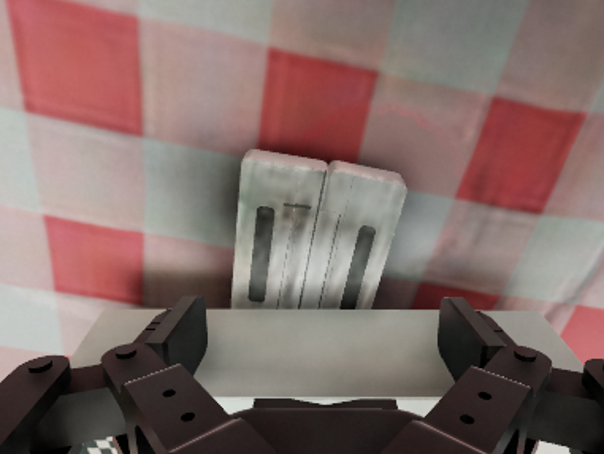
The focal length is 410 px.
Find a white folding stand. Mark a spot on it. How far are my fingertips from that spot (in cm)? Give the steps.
Where the fingertips would meet: pixel (321, 314), depth ≈ 15.5 cm
White folding stand: pixel (330, 230), depth ≈ 15.8 cm
Forward = object depth − fingertip depth = 15.8 − 15.5 = 0.3 cm
Right of the fingertips ≈ 0.3 cm
Down from the fingertips ≈ -3.2 cm
Distance = √(forward² + right² + down²) = √(0.3² + 0.3² + (-3.2)²) = 3.2 cm
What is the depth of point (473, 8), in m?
0.13
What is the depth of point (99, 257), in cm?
18.1
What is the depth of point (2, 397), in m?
0.09
